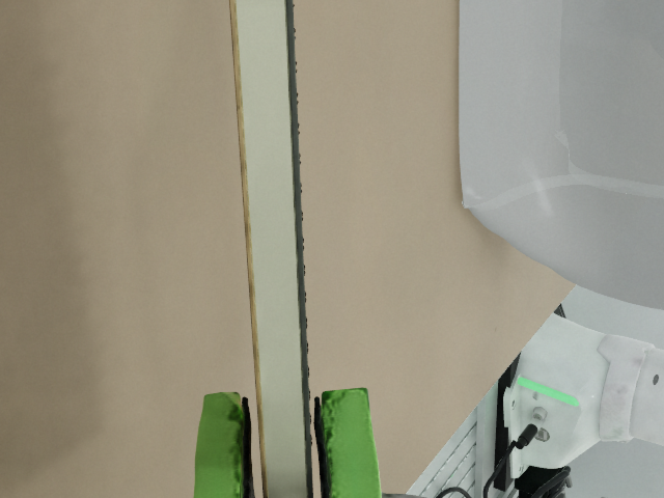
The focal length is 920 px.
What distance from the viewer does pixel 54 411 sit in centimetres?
30.5

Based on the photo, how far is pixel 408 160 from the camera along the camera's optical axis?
495mm

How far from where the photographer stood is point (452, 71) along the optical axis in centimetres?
52.2

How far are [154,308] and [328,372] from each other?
14.6 centimetres

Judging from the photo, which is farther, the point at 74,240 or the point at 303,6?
the point at 303,6

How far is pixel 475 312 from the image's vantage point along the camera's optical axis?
62.9 cm

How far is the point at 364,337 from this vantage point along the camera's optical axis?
491 mm

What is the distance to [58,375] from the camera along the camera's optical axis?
30.4 centimetres

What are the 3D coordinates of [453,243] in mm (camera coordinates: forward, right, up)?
(572, 76, 4)

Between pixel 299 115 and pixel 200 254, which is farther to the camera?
pixel 299 115

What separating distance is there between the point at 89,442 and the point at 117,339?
3.7 cm

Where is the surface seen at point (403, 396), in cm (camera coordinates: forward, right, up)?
(55.0, 4.2, -8.8)

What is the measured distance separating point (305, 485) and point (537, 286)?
0.63m

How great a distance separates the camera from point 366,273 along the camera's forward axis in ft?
1.57

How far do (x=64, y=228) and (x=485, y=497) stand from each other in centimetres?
87.2

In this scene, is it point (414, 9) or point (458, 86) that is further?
point (458, 86)

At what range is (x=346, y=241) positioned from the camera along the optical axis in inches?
17.84
